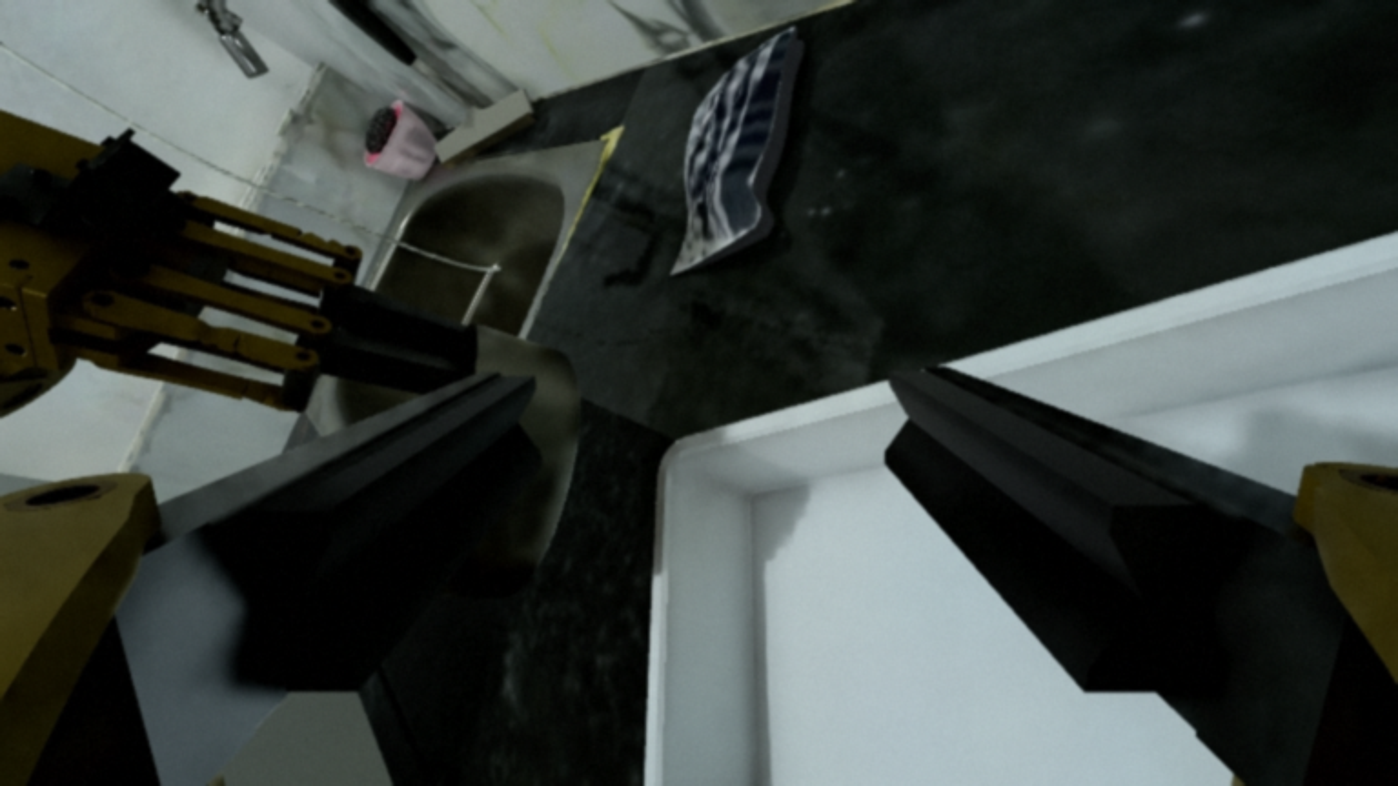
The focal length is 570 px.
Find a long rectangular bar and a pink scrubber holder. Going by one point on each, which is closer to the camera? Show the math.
Long rectangular bar: at (503, 113), depth ≈ 71.7 cm
Pink scrubber holder: at (417, 157), depth ≈ 91.2 cm
Depths: 71.7 < 91.2
Answer: long rectangular bar
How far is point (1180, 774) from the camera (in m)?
0.169
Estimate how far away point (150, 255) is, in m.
0.219
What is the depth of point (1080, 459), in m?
0.065
